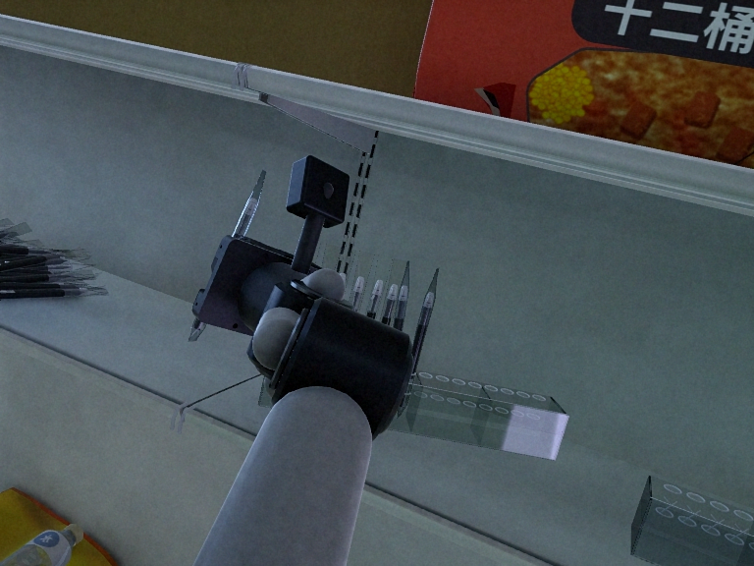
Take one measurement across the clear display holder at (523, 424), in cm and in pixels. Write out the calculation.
Real size ≈ 6.8 cm
Edges: (473, 445), (485, 383)
Size in the image = √((485 - 473)² + (445 - 383)²) = 63 px
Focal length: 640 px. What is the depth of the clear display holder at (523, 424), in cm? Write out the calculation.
Distance = focal length · real size / size in the image = 640 · 6.8 / 63 = 69.1 cm
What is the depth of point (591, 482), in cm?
62.5
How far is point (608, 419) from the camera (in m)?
0.709
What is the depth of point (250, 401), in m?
0.621
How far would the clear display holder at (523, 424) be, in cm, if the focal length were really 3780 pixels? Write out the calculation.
Distance = focal length · real size / size in the image = 3780 · 6.8 / 63 = 408.0 cm
